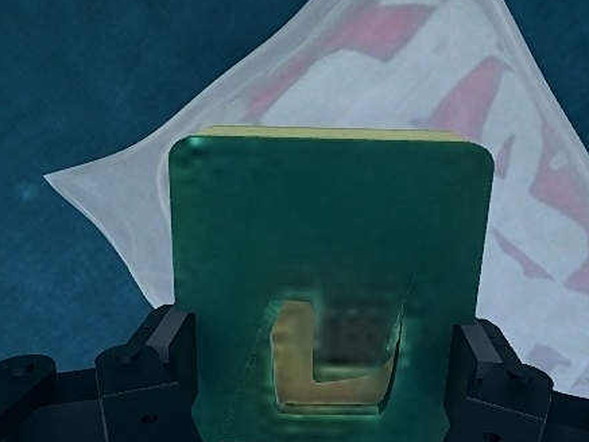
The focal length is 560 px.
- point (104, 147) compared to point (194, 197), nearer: point (194, 197)
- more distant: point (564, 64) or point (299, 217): point (564, 64)
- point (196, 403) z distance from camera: 140 mm
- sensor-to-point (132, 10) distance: 230 mm
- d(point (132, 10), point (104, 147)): 57 mm
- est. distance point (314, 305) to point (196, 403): 41 mm
